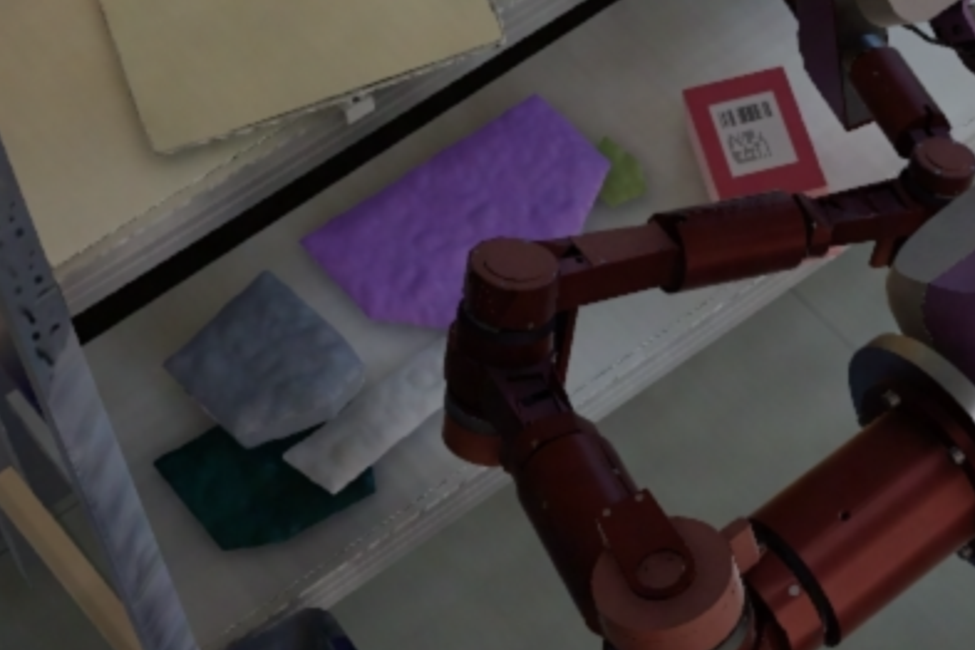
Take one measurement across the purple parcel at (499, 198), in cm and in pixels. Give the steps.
Real size ≈ 29.4 cm
Edges: (352, 297), (586, 141)
Size in pixels = sqrt((586 - 352)^2 + (297 - 141)^2) = 281 px
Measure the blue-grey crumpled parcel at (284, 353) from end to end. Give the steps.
Real size ≈ 14.7 cm
Edges: (217, 421), (321, 317)
Size in pixels = sqrt((321 - 217)^2 + (421 - 317)^2) = 147 px
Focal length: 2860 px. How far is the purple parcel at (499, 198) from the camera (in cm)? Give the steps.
Distance from the camera = focal length * real size / size in pixels = 2860 * 29.4 / 281 = 299.2 cm
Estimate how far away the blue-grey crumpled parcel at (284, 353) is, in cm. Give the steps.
Distance from the camera = focal length * real size / size in pixels = 2860 * 14.7 / 147 = 286.0 cm
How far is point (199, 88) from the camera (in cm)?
230.7
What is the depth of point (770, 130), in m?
2.95
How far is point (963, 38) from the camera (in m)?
1.75
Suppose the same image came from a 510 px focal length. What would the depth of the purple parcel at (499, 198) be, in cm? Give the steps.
Distance from the camera = focal length * real size / size in pixels = 510 * 29.4 / 281 = 53.4 cm
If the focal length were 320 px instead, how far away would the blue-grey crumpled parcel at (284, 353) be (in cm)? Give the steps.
Distance from the camera = focal length * real size / size in pixels = 320 * 14.7 / 147 = 32.0 cm
